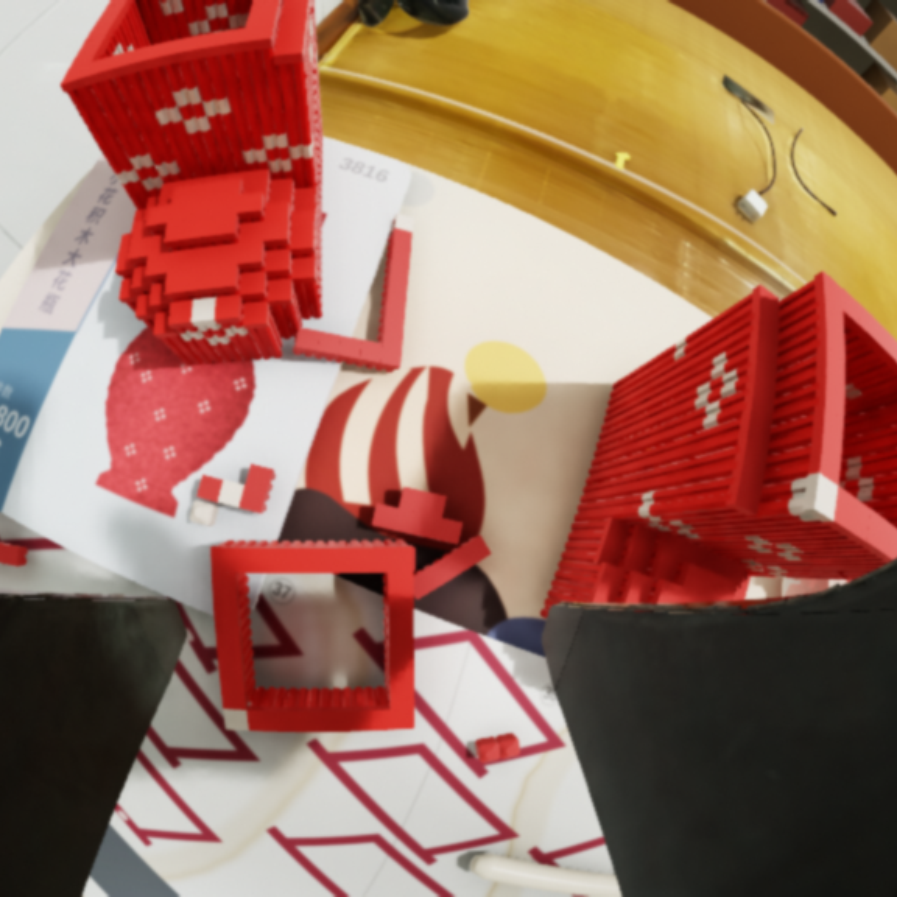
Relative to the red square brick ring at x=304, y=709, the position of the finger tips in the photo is higher.
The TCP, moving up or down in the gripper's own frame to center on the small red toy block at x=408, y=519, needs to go 1.5cm down.
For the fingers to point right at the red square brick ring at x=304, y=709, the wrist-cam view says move down.
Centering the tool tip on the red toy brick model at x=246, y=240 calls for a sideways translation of 3.3cm to the left.
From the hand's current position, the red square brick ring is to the left.
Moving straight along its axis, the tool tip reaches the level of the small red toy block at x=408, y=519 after 5.3cm.
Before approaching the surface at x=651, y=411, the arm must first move 8.4cm to the right and 2.2cm up.
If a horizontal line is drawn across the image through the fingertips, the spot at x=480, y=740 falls below it.
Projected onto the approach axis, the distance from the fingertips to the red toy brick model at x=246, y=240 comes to 6.3cm.
